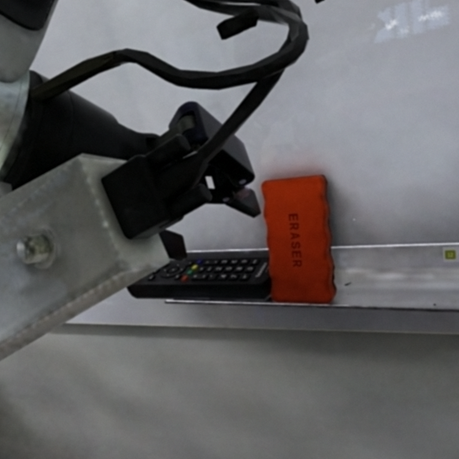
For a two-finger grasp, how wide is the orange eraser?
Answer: 0.057 m
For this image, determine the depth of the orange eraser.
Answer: 0.358 m
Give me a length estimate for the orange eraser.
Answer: 0.109 m
